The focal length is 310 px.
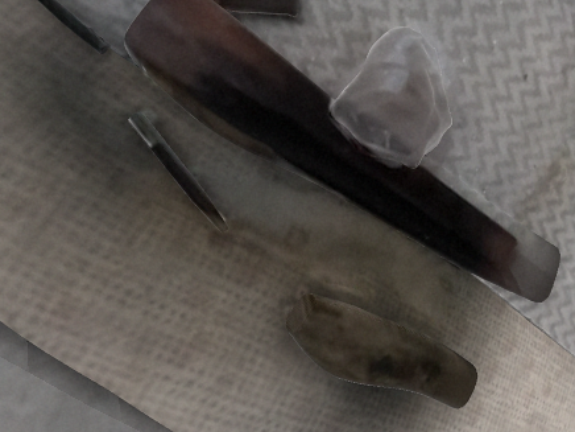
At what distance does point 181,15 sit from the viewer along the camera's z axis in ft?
0.520

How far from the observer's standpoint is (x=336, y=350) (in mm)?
162

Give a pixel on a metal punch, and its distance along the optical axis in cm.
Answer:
(195, 188), 16.1 cm

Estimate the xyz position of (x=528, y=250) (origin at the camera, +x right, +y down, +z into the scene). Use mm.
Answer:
(205, 29, 259)

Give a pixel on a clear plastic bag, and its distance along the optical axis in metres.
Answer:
(372, 106), 0.173 metres

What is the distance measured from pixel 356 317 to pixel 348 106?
0.117m

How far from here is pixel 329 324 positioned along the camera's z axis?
0.527 ft

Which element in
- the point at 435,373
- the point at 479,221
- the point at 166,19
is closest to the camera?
the point at 166,19

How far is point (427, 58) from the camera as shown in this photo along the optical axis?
0.633 feet

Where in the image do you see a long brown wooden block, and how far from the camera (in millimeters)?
[278,128], 179 millimeters

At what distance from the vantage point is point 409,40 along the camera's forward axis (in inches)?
7.43

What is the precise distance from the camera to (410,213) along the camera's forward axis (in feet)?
0.711

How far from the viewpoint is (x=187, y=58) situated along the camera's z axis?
160 millimetres

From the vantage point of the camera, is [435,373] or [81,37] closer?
[81,37]

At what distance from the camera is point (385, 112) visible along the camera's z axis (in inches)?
6.77

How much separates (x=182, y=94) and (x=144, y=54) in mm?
24

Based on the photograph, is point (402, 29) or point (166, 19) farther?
point (402, 29)

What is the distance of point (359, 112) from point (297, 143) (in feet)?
0.127

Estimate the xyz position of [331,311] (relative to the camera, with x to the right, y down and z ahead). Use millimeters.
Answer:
(23, 50, 163)

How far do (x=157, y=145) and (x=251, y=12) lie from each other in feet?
0.369
